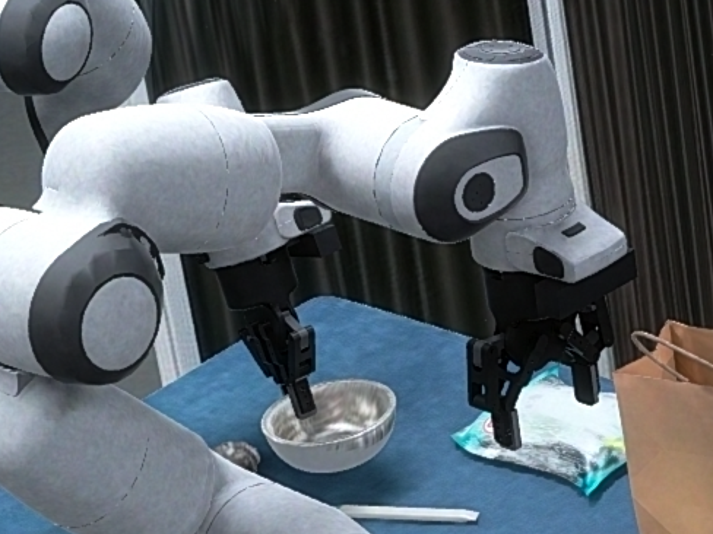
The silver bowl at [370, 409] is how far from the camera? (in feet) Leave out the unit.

12.0

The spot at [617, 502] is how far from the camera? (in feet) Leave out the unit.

11.6

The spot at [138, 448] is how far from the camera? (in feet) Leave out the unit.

8.8

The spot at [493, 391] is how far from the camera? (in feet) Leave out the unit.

9.7

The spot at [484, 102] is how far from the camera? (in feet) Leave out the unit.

9.4

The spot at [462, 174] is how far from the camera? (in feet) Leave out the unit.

9.3

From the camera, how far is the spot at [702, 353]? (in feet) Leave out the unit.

10.7

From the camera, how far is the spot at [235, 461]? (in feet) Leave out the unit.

12.2

